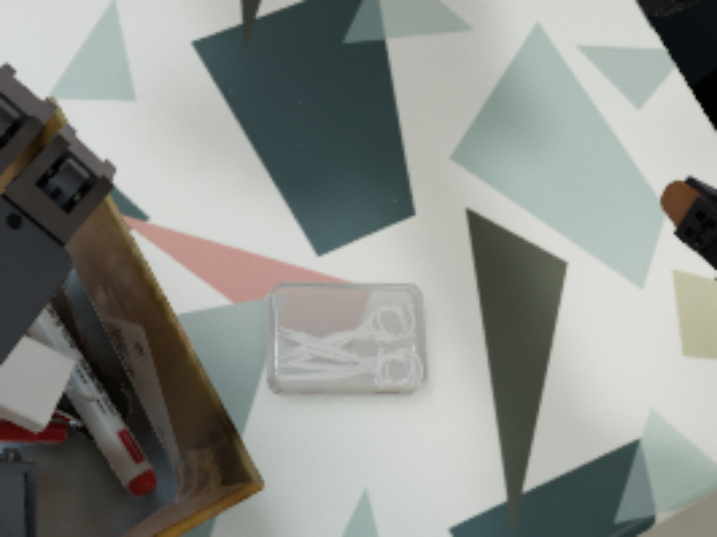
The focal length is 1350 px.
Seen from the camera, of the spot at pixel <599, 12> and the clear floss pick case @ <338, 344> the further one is the spot at pixel <599, 12>.
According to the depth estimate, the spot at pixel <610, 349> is 757 mm from the camera.
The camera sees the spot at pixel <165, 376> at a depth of 618 mm.
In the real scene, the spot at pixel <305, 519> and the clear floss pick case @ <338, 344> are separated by 89 mm, point to point.
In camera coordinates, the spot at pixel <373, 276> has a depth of 735 mm.
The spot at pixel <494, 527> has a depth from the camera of 716 mm.
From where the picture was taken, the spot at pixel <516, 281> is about 754 mm away.
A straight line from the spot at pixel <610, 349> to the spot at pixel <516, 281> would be 63 mm long.
